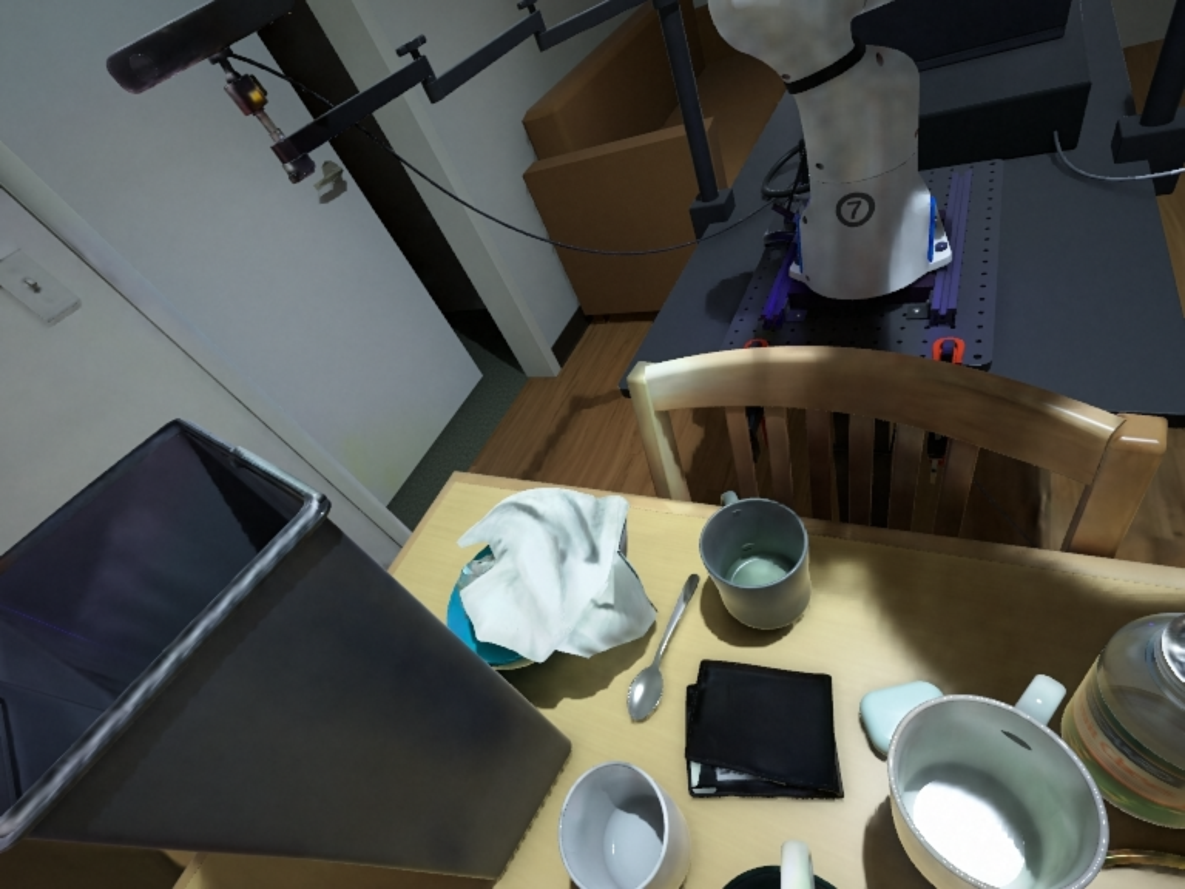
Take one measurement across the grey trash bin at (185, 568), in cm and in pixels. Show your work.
True span ≈ 18.6 cm
Opposite edges: (275, 857), (295, 477)
Span in the image = √((295 − 275)² + (857 − 477)²) = 381 px
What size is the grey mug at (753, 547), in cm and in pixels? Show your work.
True span ≈ 11.4 cm
Opposite edges: (750, 498), (759, 627)
Span in the image = √((759 − 750)² + (627 − 498)²) = 129 px
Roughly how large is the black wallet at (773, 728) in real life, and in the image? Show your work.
True span ≈ 11.3 cm
Opposite edges: (685, 727), (834, 730)
Span in the image = √((834 − 685)² + (730 − 727)²) = 149 px
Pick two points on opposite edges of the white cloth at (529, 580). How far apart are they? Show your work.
True span ≈ 15.5 cm
Opposite edges: (461, 598), (626, 555)
Span in the image = √((626 − 461)² + (598 − 555)²) = 171 px
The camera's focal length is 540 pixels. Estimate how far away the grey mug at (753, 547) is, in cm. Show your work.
Distance from the camera = focal length × true span / span in the image = 540 × 11.4 / 129 = 47.7 cm
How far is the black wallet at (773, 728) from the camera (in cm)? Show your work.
Distance from the camera = focal length × true span / span in the image = 540 × 11.3 / 149 = 41.0 cm
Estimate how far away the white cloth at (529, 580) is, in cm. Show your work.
Distance from the camera = focal length × true span / span in the image = 540 × 15.5 / 171 = 48.9 cm
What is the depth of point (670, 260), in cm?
198.3
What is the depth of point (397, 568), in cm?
71.2
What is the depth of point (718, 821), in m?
0.405
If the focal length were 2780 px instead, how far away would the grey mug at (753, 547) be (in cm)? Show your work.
Distance from the camera = focal length × true span / span in the image = 2780 × 11.4 / 129 = 245.7 cm
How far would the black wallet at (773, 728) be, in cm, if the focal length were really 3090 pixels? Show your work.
Distance from the camera = focal length × true span / span in the image = 3090 × 11.3 / 149 = 234.3 cm
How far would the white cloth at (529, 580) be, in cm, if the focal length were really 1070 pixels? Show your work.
Distance from the camera = focal length × true span / span in the image = 1070 × 15.5 / 171 = 97.0 cm
